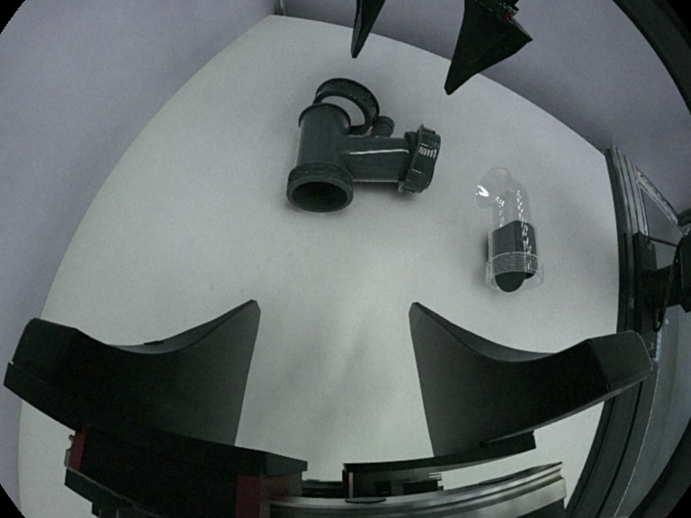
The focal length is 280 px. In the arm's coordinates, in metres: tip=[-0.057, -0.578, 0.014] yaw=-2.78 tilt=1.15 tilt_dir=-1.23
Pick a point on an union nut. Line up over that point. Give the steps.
Union nut: pixel (425, 153)
Spot straight below the gripper: (328, 315)
Offset right in the picture ≈ 0.076 m
Offset up in the picture ≈ 0.128 m
Picture right, in the arm's axes = (cos(yaw), sin(yaw)) = (cos(-2.78), sin(-2.78)) = (-0.935, -0.354)
Picture up, in the arm's axes = (-sin(yaw), cos(yaw)) = (0.354, -0.935)
Move = offset right · picture right + offset up · picture up = 0.076 · (-0.935, -0.354) + 0.128 · (0.354, -0.935) = (-0.026, -0.147) m
Goal = tip + move = (-0.057, -0.578) + (-0.026, -0.147) = (-0.083, -0.725) m
Length of the move = √((-0.026)² + (-0.147)²) = 0.149 m
Lined up to begin with (within 0.02 m)? 0.149 ≥ 0.02, so no
